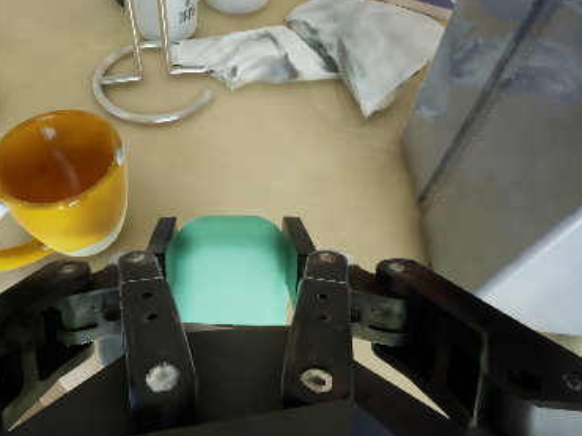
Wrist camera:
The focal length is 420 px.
Of the two, the white cloth at x=221, y=54 and the point at x=411, y=376, which one is farther back? Answer in JSON.
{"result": "white cloth at x=221, y=54"}

Let me know the depth of the crumpled white sheet at x=387, y=49. (Unit: inches) Round it. Answer in JSON.
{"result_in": 17}

Looking at this photo, is the point at x=96, y=432 or the point at x=5, y=216 farther from where the picture was taken? Answer in JSON.
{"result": "point at x=5, y=216"}

Say how far the crumpled white sheet at x=387, y=49 is from the white cloth at x=221, y=54. (Unit: inches) Round it. Answer in JSON.
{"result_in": 7}

Which one is less deep in the scene, the point at x=383, y=354 or the point at x=428, y=173? Answer in JSON.
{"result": "point at x=383, y=354"}

For this image, determine the depth of the point at x=283, y=205. (Unit: inches) Round it. Answer in JSON.
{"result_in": 15}

